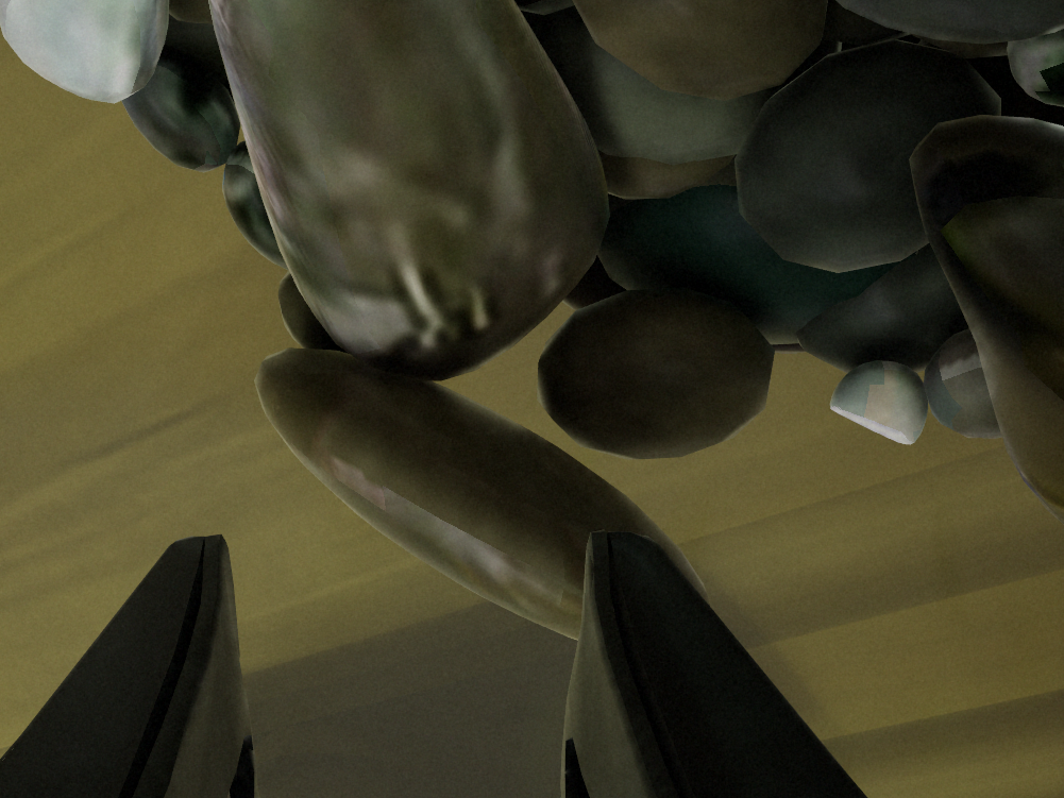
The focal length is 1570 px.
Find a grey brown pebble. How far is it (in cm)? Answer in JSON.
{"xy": [375, 29], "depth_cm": 15.4}
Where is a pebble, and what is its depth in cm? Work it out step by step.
Pixel: (894, 395)
Opposite edges: (845, 375), (926, 416)
Apparent size = √((926 - 845)² + (416 - 375)²) = 91 px
True size ≈ 1.1 cm
Distance from the camera = focal length · true size / apparent size = 1570 · 1.1 / 91 = 19.0 cm
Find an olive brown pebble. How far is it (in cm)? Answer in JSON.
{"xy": [508, 475], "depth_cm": 17.2}
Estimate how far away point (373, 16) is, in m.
0.15
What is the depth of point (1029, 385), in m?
0.15
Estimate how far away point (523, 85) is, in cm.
16.9
